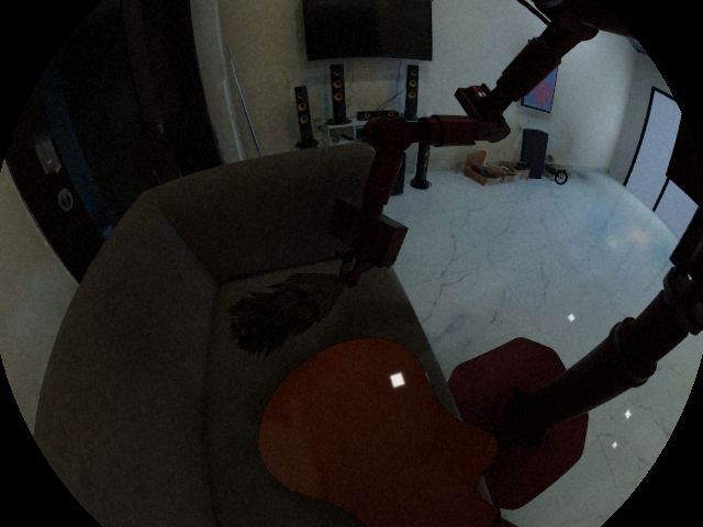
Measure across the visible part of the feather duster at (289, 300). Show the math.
True size: about 9.6 cm
Edges: (281, 282), (303, 332)
Size in the image = sqrt((303 - 281)^2 + (332 - 282)^2) = 55 px
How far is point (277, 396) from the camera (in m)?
0.42
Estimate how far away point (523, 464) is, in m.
0.45
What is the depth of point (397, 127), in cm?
35.8
